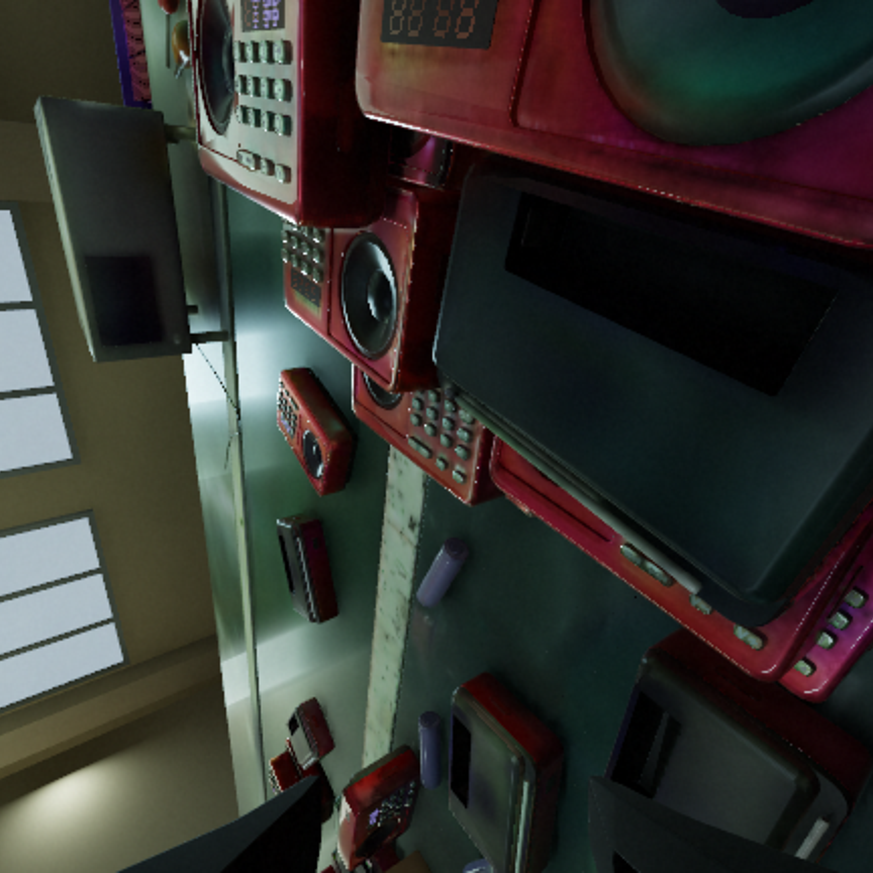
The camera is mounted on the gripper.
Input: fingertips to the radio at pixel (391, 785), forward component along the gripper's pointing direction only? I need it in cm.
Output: 34.0 cm
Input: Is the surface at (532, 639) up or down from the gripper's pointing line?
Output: Down
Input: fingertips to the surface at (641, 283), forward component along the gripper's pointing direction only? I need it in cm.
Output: 0.6 cm
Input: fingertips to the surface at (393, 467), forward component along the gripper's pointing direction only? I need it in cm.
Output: 28.8 cm
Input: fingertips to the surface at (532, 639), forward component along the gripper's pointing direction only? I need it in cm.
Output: 19.7 cm
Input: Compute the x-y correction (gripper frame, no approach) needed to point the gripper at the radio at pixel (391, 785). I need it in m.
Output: Left by 0.037 m, down by 0.215 m
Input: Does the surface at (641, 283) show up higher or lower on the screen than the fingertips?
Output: Higher
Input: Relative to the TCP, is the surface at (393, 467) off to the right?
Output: No
